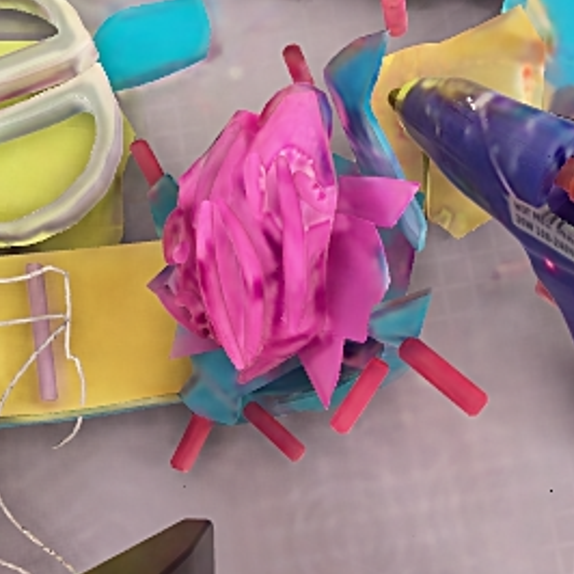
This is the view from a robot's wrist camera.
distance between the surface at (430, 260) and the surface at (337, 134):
5.5 centimeters
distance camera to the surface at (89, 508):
23.8 centimeters
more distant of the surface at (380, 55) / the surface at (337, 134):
the surface at (337, 134)
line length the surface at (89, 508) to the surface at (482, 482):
12.8 centimeters
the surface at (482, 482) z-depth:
22.7 centimeters
